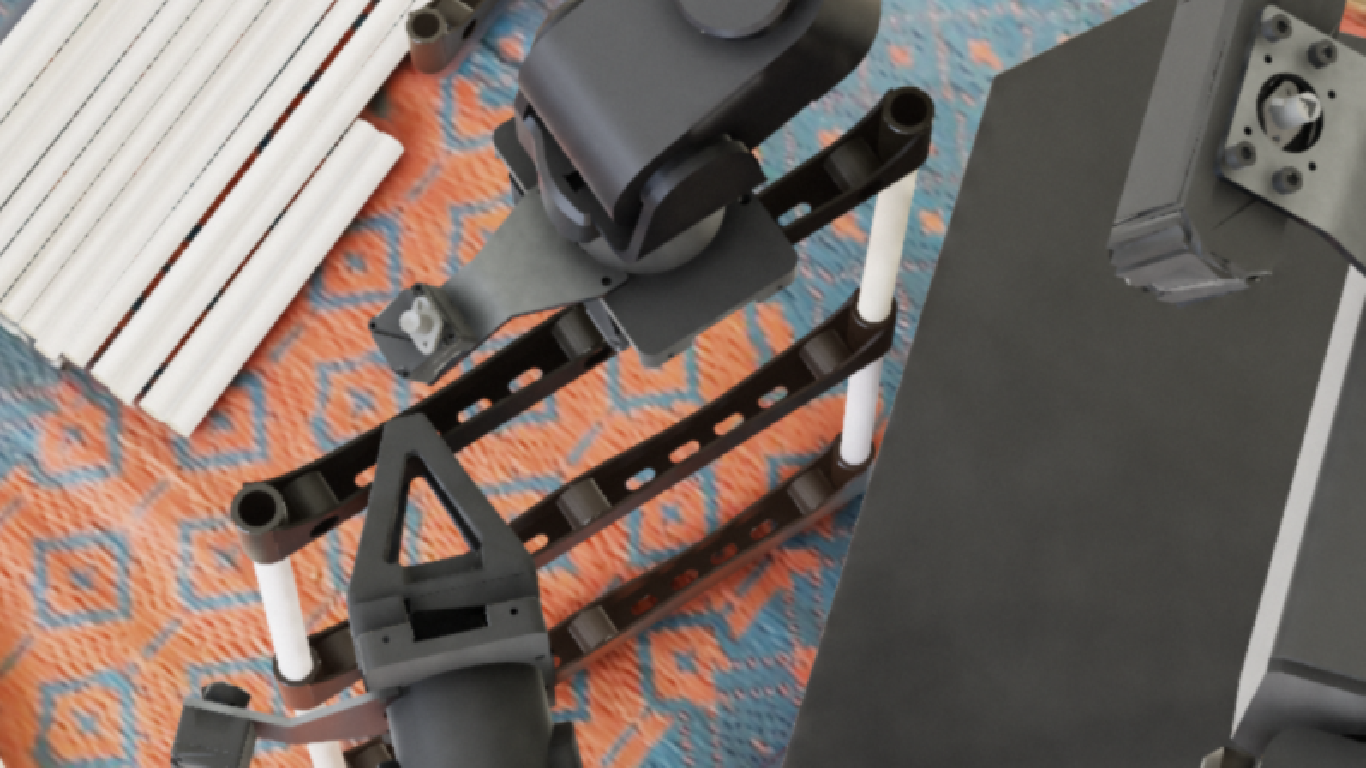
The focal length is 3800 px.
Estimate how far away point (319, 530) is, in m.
1.384
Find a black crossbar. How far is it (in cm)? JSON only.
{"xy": [895, 155], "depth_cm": 140.6}
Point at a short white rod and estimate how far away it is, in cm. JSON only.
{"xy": [350, 199], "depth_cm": 183.1}
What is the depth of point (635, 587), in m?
1.756
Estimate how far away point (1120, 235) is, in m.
0.983
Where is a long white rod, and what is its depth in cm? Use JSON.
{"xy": [26, 62], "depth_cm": 186.9}
